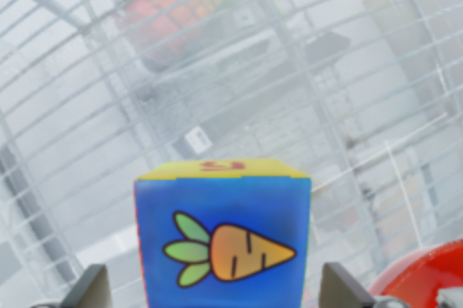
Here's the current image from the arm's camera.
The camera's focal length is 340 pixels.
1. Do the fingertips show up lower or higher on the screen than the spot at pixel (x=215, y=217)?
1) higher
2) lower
2)
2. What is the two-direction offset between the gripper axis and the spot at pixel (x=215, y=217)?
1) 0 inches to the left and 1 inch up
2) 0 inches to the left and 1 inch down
1)
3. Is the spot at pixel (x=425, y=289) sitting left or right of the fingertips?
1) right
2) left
1)
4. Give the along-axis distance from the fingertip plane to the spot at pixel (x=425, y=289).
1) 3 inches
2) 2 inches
1)
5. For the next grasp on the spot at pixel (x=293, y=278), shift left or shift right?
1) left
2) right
2)
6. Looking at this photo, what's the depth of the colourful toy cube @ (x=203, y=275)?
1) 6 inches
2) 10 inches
1)
